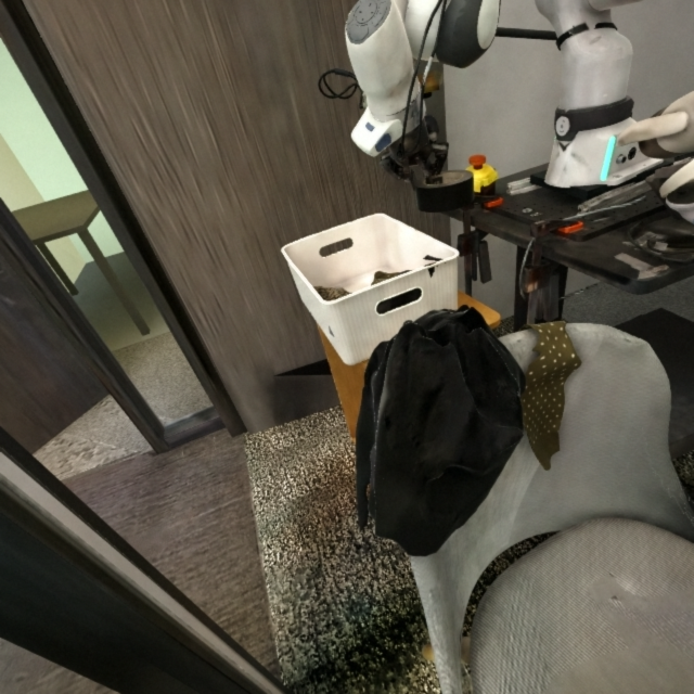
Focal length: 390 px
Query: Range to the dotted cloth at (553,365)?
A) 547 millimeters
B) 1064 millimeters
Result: A
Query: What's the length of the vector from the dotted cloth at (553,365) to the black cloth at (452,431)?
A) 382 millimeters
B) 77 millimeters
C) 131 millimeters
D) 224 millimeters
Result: D
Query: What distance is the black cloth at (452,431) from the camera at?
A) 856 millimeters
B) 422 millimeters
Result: B
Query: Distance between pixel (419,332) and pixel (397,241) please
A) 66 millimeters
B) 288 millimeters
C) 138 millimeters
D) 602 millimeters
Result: D
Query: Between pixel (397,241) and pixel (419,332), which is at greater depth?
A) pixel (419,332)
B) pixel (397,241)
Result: B
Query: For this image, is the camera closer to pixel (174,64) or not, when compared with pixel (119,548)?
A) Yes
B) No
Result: B
